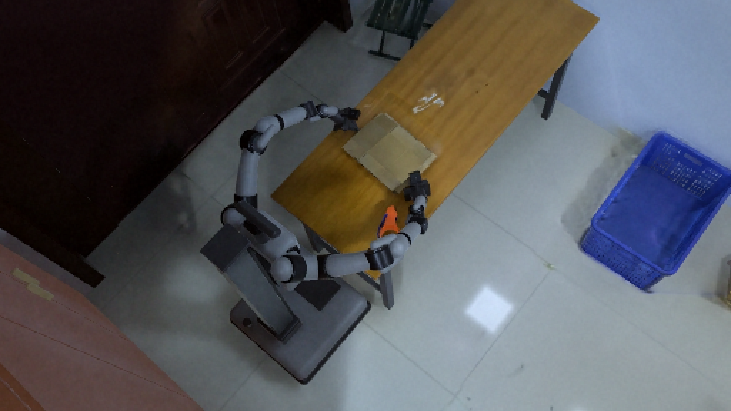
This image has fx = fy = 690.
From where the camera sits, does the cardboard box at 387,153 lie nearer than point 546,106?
yes
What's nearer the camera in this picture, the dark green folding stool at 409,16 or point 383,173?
point 383,173
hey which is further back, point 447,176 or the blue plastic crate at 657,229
the blue plastic crate at 657,229
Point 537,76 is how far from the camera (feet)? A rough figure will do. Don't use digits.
nine feet
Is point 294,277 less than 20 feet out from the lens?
yes
